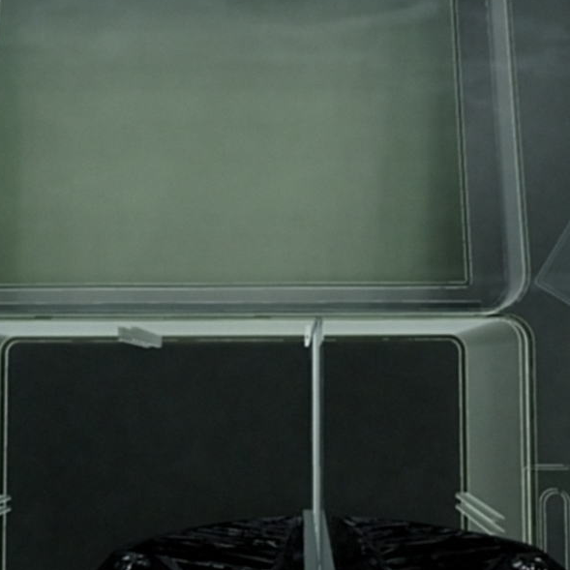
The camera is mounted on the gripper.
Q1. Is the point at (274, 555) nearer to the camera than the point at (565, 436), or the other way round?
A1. The point at (274, 555).

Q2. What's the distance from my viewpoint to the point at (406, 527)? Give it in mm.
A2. 93 mm.

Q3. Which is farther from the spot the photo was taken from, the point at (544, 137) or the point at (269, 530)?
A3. The point at (544, 137).

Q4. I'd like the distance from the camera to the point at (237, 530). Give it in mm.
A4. 89 mm.

